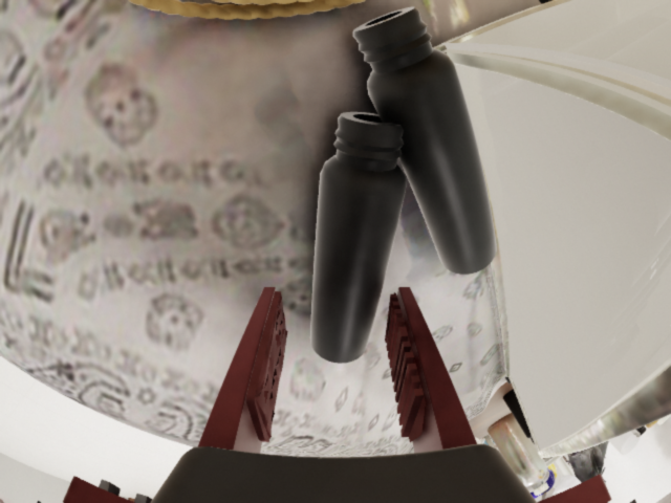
Q: Find out if the spot at pixel x=224, y=93 is farther than 0.09 metres from the camera
A: Nope
Q: I'd like the distance from the camera to the black container at pixel x=375, y=203. [meters]
A: 0.072 metres
Q: Give me the direct distance from the black container at pixel x=375, y=203 to the spot at pixel x=47, y=219. [meters]
A: 0.094 metres
